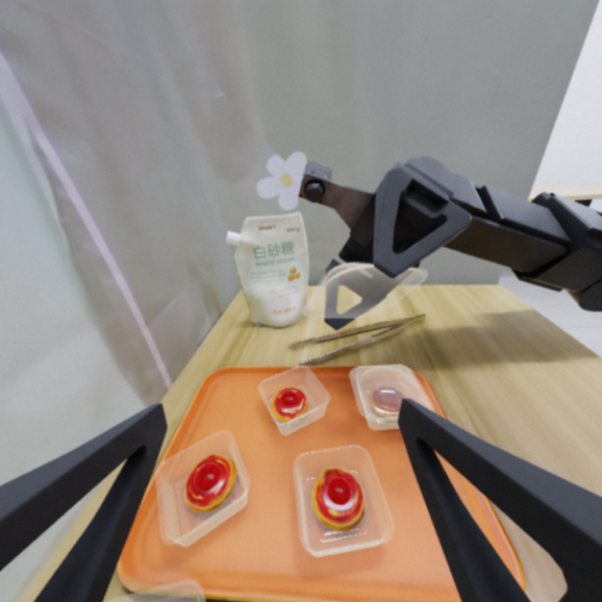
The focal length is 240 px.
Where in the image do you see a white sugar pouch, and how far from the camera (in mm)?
[268, 258], 414 mm

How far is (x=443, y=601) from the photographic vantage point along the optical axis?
15.6 centimetres

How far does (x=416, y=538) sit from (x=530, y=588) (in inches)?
2.80

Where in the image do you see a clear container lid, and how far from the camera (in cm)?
[347,281], 19.7 cm

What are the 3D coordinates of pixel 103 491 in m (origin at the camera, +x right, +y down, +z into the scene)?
(-0.188, 0.181, 0.231)

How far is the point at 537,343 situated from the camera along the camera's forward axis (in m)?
0.377

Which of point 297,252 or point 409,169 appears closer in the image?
point 409,169

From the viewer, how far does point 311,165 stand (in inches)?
9.13

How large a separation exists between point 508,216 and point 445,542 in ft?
1.016

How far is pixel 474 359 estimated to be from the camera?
35.6 centimetres

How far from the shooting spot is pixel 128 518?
0.077m

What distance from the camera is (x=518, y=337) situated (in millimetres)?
393

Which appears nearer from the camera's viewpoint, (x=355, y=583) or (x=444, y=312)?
(x=355, y=583)

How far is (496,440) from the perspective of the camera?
0.252 meters

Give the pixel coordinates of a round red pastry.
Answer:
(210, 491)

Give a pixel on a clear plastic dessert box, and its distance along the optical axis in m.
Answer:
[191, 524], 0.202 m

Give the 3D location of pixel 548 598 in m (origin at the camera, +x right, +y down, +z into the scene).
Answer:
(0.164, 0.197, 0.161)

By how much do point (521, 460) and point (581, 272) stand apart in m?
0.386

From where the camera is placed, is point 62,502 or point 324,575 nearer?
point 62,502

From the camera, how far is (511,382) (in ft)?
1.038

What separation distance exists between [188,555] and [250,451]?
0.085 metres
